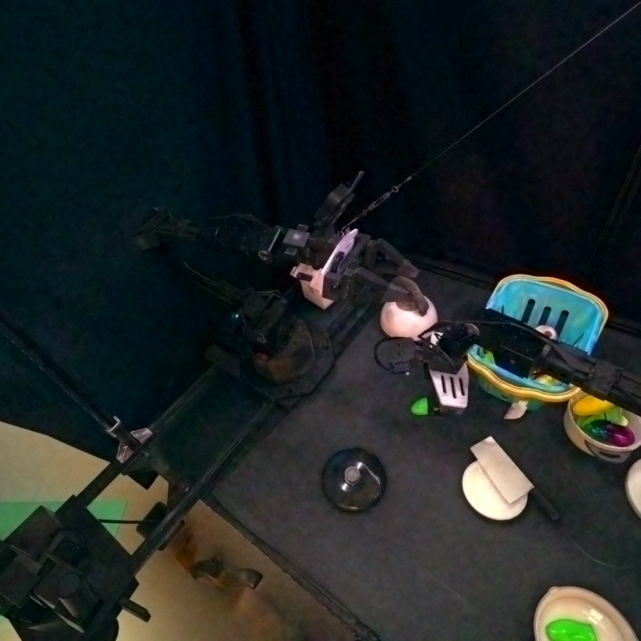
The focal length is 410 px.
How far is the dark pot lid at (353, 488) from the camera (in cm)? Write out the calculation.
Real size ≈ 11.1 cm
Edges: (353, 447), (353, 513)
Size in the image = 513 − 447 = 66 px
Depth = focal length × real size / size in the image = 410 × 11.1 / 66 = 69.0 cm
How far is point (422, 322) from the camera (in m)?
0.881
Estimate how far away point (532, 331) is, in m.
0.551
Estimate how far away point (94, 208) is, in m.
0.616
